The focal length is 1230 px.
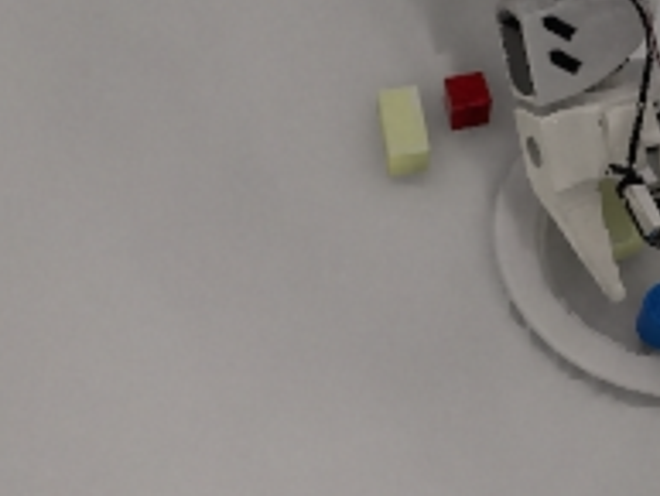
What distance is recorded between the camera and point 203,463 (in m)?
0.551

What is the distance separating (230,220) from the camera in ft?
2.019

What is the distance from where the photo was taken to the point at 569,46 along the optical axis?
0.491 meters

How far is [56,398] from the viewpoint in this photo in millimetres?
571

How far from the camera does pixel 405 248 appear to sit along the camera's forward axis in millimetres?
603

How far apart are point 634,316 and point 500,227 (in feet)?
0.251

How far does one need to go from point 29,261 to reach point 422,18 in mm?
245

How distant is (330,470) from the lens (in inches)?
21.50

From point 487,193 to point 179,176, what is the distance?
0.510ft

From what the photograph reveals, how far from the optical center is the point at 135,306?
1.947ft

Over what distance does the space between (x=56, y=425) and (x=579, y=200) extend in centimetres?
25.6

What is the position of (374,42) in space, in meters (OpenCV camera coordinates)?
(0.024, -0.110, 0.668)

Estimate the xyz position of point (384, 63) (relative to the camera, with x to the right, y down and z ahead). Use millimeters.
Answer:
(30, -98, 661)

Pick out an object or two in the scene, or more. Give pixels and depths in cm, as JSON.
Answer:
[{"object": "pale yellow block", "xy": [408, 114], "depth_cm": 62.0}]

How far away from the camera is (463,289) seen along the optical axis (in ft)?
1.935
